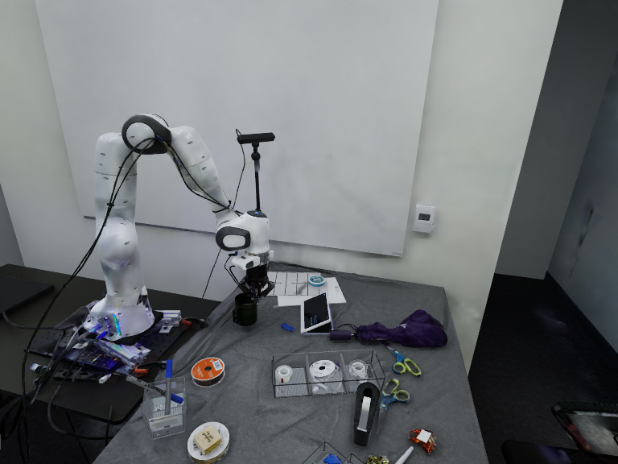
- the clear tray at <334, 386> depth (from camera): 100 cm
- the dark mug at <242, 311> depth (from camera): 123 cm
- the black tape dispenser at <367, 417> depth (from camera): 89 cm
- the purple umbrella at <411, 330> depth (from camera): 121 cm
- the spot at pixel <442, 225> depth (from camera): 153 cm
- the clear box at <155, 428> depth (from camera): 85 cm
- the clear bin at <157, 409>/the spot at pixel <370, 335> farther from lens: the spot at pixel <370, 335>
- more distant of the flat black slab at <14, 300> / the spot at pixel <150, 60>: the spot at pixel <150, 60>
